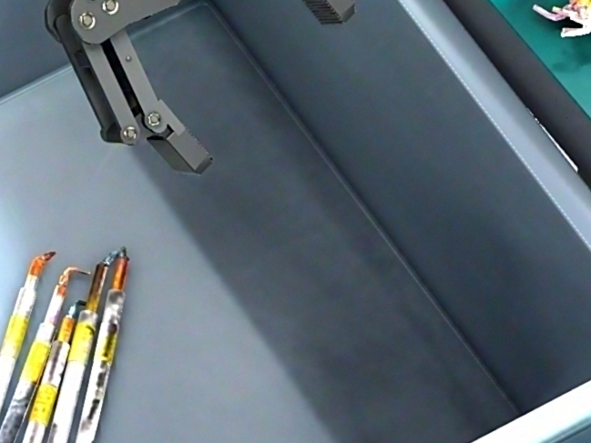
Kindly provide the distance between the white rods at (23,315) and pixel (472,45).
about 30 cm
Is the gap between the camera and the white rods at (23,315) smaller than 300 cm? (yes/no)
yes
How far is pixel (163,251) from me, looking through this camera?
about 127 cm
